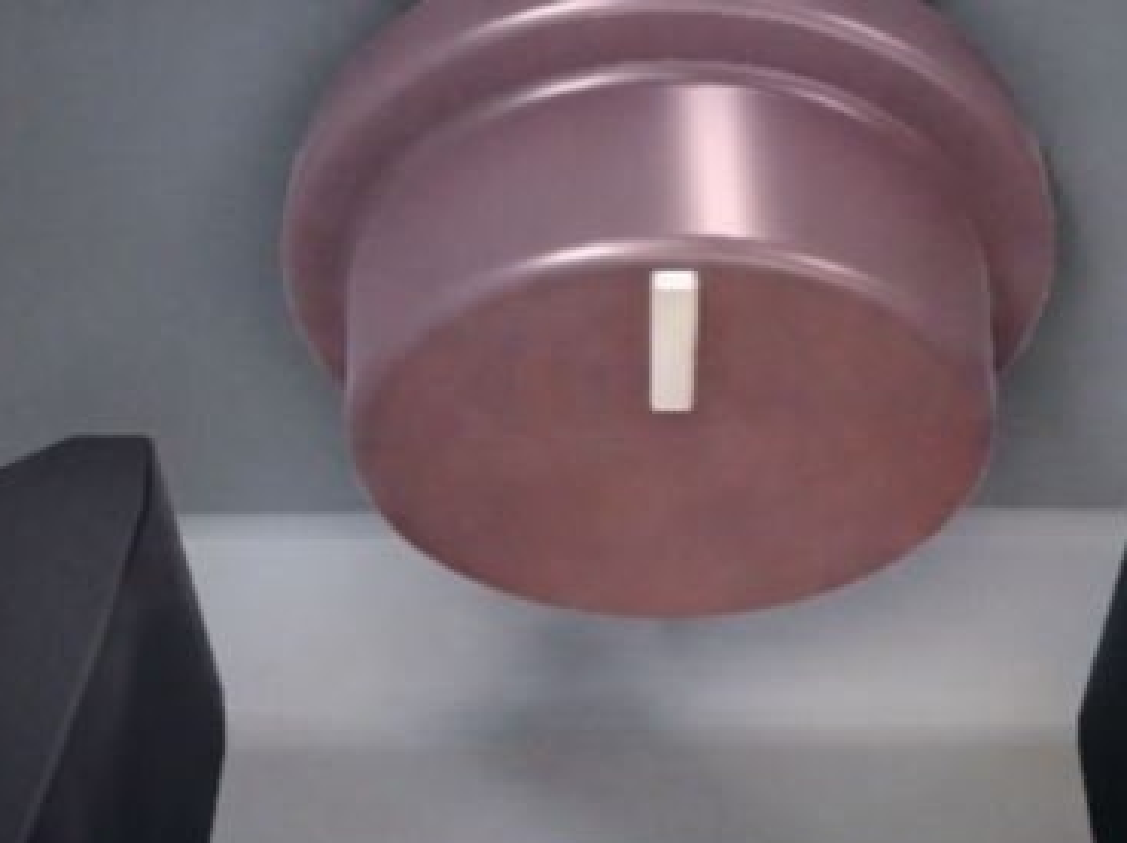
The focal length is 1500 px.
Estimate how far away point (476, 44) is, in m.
0.080
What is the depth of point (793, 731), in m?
0.131
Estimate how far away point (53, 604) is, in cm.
7.2
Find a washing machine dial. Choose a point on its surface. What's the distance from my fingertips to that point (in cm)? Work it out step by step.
Where the fingertips would meet: at (642, 522), depth ≈ 9.0 cm
Washing machine dial: at (635, 381), depth ≈ 8.3 cm
Ahead = object depth − fingertip depth = 8.3 − 9.0 = -0.7 cm
Right of the fingertips ≈ 0.0 cm
Down from the fingertips ≈ -0.8 cm
Straight-line distance = √(ahead² + right² + down²) = √((-0.7)² + 0.0² + (-0.8)²) = 1.1 cm
